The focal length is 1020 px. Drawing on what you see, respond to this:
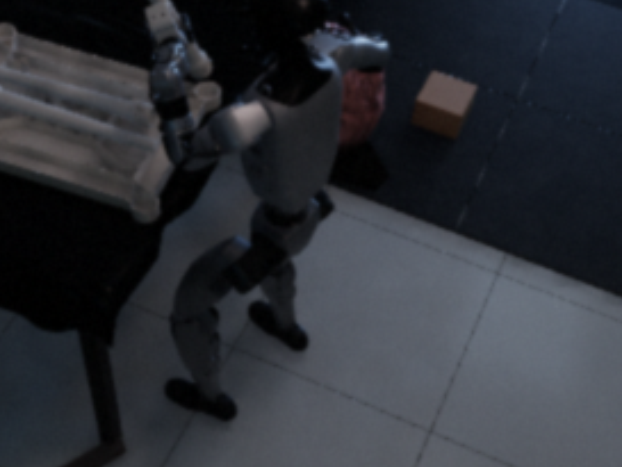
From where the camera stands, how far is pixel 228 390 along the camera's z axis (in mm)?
2742

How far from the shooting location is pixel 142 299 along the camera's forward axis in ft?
9.54

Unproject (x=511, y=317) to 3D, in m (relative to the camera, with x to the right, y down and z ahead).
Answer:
(0.583, 0.246, 2.962)

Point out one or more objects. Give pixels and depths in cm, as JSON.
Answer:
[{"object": "black table cover", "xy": [55, 256], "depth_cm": 206.2}, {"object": "small carton", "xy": [431, 112], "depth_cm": 333.4}]

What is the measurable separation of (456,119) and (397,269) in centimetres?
58.6

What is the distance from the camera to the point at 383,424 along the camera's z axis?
2.71m

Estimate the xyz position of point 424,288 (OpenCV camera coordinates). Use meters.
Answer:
(0.336, 0.162, 3.005)

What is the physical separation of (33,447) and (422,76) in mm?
1825

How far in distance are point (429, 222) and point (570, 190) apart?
0.49m

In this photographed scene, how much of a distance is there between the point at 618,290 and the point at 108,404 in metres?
1.55

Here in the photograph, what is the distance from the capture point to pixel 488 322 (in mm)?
2946

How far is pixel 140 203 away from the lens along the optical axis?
215.8cm

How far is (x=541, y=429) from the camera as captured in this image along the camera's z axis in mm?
2739

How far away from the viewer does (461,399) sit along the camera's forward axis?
2.78 m

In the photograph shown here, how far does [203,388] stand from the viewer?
258.4 cm
